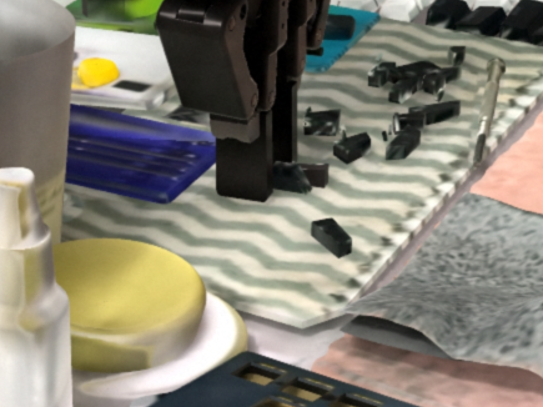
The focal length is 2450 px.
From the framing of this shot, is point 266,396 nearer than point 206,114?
Yes

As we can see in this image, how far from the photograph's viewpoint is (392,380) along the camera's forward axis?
84.9 centimetres

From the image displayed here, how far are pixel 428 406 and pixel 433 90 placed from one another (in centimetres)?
25.3

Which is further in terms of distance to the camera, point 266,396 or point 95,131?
point 95,131

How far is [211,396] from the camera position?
808 millimetres

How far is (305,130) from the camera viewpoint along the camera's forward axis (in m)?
1.020

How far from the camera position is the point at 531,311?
0.847 metres

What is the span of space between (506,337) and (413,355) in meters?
0.040

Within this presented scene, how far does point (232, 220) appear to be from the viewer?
3.122 feet

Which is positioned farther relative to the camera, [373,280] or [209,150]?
[209,150]

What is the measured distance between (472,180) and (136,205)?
0.459 ft

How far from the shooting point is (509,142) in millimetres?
1030

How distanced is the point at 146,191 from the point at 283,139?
0.197 ft

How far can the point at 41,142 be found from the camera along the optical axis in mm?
871

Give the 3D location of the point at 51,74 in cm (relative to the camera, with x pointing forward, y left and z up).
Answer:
(86.2, 7.7, 4.5)

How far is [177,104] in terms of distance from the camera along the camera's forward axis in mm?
1048

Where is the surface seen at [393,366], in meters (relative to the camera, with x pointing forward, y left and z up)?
(0.857, -0.043, -0.057)
